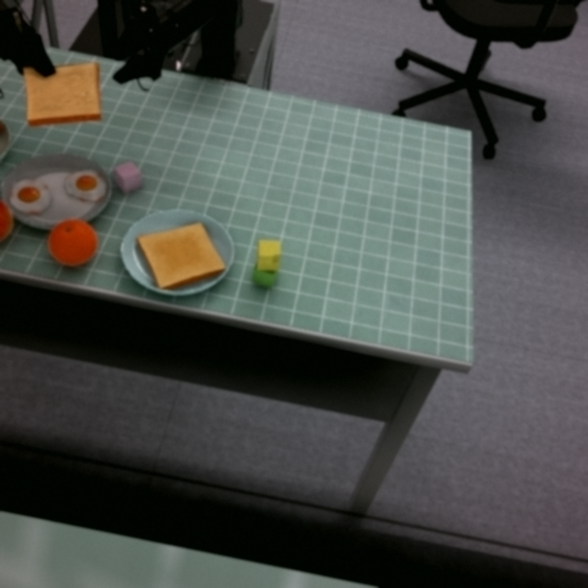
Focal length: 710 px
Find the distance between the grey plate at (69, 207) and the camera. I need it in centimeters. 120.7
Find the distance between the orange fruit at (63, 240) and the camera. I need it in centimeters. 108.6
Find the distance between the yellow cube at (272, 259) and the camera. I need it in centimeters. 111.2
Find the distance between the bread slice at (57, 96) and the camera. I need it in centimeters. 109.4
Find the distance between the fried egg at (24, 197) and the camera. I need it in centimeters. 118.7
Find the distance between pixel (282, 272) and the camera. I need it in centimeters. 118.0
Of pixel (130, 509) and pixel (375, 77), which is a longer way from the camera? pixel (375, 77)
